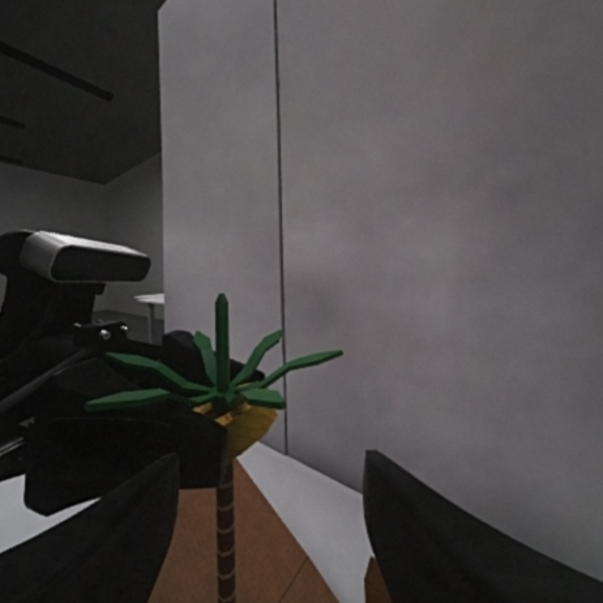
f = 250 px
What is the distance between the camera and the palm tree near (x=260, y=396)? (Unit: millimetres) Around 95 mm.
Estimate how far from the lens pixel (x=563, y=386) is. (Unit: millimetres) Around 297 mm.
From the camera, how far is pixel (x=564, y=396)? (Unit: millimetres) Around 298 mm.
